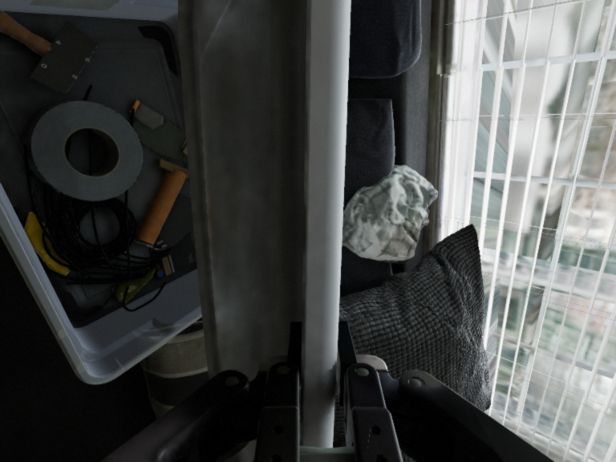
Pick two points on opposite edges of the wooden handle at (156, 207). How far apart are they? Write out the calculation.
Real span ≈ 16.4 cm
Endpoints: (144, 241), (173, 163)
Apparent span = √((173 - 144)² + (241 - 163)²) = 83 px
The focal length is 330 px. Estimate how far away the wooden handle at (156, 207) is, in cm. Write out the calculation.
Distance from the camera = focal length · real span / apparent span = 330 · 16.4 / 83 = 65.2 cm
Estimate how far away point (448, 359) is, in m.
0.718
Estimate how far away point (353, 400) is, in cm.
10.8
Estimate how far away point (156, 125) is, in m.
0.632
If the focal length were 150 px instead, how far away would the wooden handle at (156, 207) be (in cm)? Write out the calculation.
Distance from the camera = focal length · real span / apparent span = 150 · 16.4 / 83 = 29.6 cm
